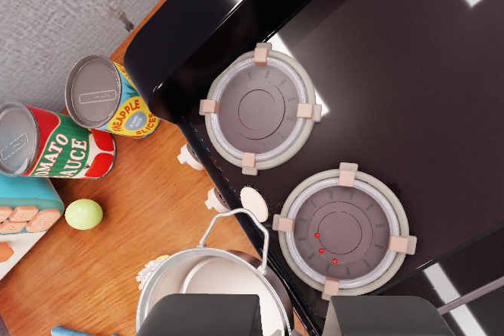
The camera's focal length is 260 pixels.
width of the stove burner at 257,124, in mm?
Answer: My estimate is 87 mm.
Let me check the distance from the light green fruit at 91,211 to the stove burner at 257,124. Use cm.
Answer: About 22.5 cm.
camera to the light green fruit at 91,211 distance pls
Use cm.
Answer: The camera is 29.1 cm from the light green fruit at 91,211.
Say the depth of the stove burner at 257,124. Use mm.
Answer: Roughly 197 mm from the viewpoint.
